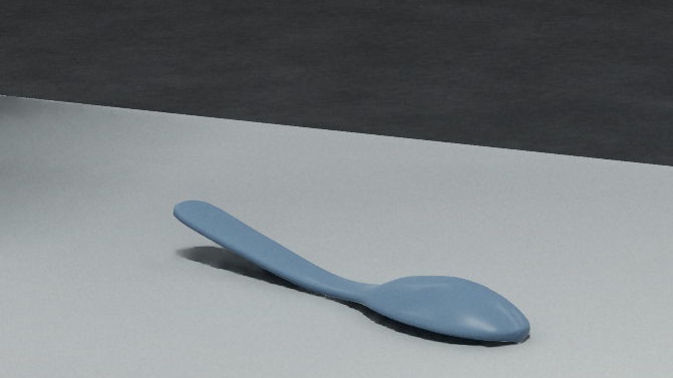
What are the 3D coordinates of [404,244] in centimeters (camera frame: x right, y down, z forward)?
(2.3, 1.8, 125.4)

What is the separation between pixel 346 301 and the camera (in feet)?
3.887

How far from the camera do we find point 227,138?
4.621 feet

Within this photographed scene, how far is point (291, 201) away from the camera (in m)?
1.313

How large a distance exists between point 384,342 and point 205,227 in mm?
110

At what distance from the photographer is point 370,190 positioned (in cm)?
132.8

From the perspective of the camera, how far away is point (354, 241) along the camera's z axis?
4.128 ft

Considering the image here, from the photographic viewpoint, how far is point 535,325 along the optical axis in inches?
45.50

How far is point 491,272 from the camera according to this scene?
121.7 centimetres

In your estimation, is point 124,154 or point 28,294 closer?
point 28,294

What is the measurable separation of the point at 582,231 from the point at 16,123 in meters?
0.268

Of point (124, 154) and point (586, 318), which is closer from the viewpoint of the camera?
point (586, 318)

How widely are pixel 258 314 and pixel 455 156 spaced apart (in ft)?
0.728

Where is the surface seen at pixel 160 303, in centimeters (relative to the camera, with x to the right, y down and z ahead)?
(-5.5, 3.6, 118.5)

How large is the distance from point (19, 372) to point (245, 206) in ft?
0.690

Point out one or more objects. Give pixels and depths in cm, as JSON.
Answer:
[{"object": "blue spoon", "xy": [440, 294], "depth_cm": 114.5}]

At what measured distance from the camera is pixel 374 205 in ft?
4.286

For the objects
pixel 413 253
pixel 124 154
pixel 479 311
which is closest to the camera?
pixel 479 311
